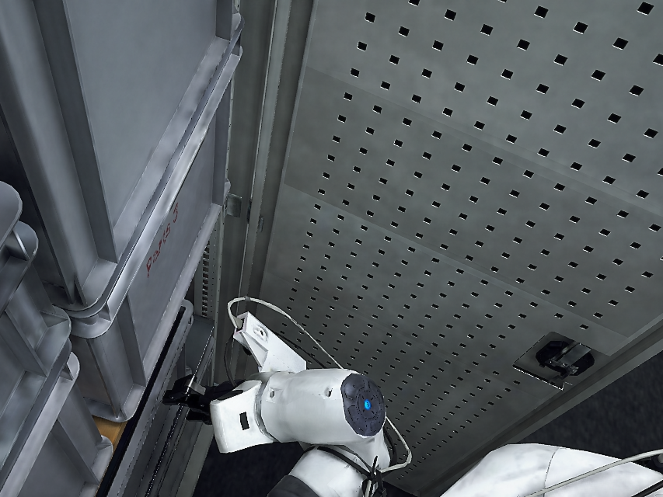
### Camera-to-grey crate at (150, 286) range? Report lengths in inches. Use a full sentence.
The camera depth at the grey crate at (150, 286) is 28.5 inches.

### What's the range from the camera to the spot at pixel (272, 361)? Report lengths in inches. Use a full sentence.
The depth of the spot at pixel (272, 361) is 34.2 inches.

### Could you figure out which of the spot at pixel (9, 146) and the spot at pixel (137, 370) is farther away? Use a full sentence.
From the camera's viewpoint, the farther of the spot at pixel (9, 146) and the spot at pixel (137, 370) is the spot at pixel (137, 370).

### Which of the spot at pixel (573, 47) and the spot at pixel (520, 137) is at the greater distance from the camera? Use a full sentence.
Of the pair the spot at pixel (573, 47) and the spot at pixel (520, 137), the one farther out is the spot at pixel (520, 137).

